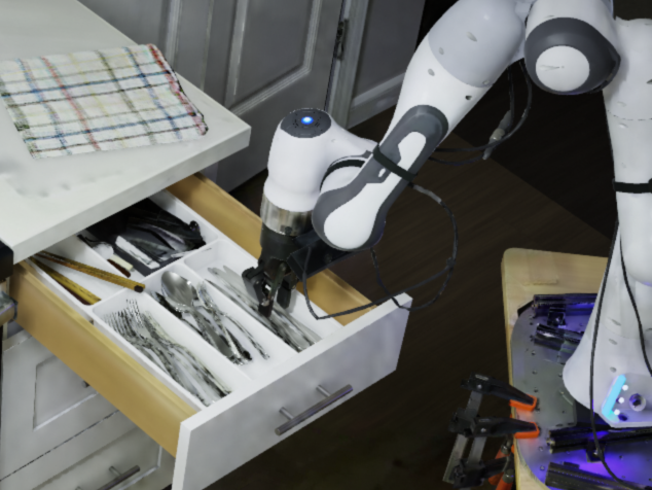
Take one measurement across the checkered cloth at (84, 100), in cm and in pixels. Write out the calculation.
Actual size ~ 28.3 cm
Edges: (7, 110), (182, 89)
Size in pixels = sqrt((182 - 7)**2 + (110 - 89)**2) = 176 px
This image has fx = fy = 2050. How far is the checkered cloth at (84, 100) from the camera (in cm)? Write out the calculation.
Distance from the camera = focal length * actual size / size in pixels = 2050 * 28.3 / 176 = 329.6 cm
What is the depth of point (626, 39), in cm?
262.1
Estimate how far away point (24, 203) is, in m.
2.994
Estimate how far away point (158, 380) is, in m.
2.888
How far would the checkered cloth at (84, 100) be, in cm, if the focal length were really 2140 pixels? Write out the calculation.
Distance from the camera = focal length * actual size / size in pixels = 2140 * 28.3 / 176 = 344.1 cm
